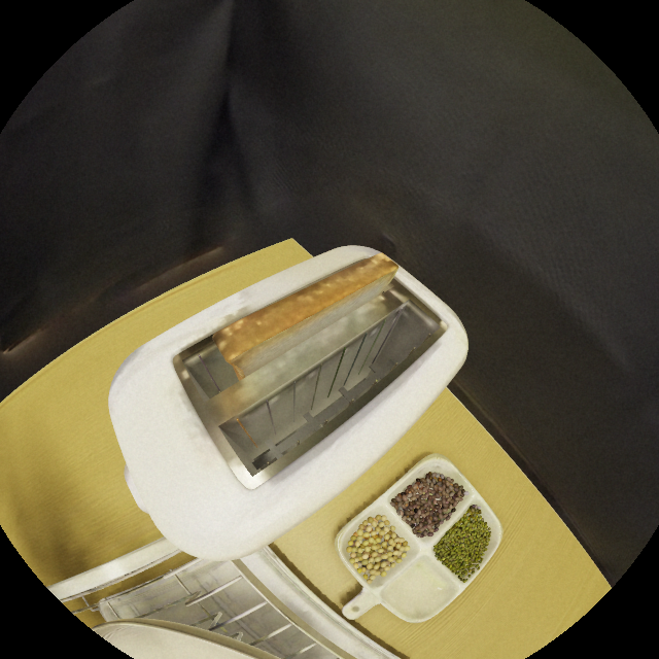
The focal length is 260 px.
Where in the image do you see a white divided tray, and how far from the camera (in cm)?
[409, 584], 17.8 cm

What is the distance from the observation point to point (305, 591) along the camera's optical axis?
0.156 metres

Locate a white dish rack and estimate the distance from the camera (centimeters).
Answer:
(159, 552), 9.9 centimeters

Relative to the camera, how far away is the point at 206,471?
0.322 feet

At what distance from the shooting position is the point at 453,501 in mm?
229

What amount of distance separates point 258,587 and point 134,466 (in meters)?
0.130

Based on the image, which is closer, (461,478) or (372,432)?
(372,432)

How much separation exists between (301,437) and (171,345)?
0.365 feet

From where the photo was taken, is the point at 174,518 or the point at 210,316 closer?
the point at 174,518

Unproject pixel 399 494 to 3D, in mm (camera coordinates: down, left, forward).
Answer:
(175, -73, 235)

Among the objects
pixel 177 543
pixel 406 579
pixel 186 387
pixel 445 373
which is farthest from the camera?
pixel 406 579

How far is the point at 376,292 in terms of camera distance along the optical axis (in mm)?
168

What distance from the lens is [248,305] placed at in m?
0.155

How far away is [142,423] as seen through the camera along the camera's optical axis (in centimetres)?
10.4

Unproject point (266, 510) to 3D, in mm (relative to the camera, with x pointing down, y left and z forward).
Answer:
(77, 27, 92)

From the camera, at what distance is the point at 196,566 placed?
15.2 cm

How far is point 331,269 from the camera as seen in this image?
0.183 meters

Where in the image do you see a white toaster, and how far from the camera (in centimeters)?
(339, 421), 12.4 centimeters

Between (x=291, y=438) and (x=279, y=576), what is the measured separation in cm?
15.8

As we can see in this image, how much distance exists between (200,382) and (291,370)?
0.069 meters
